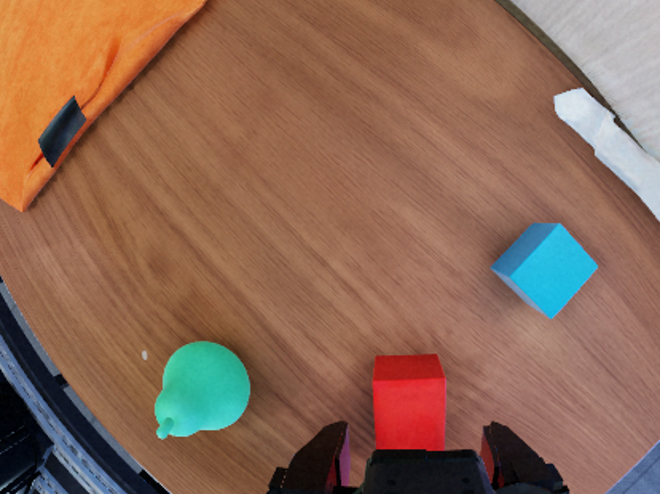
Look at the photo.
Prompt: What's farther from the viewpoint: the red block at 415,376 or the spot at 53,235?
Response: I think the spot at 53,235.

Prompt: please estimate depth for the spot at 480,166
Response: Somewhere near 15.9 centimeters.

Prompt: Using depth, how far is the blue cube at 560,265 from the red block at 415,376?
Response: They're about 7.2 centimeters apart.

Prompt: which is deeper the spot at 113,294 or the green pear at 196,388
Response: The spot at 113,294 is the farther one.

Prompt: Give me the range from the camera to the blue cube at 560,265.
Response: The camera is 12.8 centimeters from the blue cube at 560,265.

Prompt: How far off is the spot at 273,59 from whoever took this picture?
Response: Roughly 17.0 centimeters from the viewpoint.

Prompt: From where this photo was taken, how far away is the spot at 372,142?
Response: I'd estimate 16.6 centimeters.

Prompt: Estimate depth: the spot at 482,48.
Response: Roughly 15.4 centimeters.

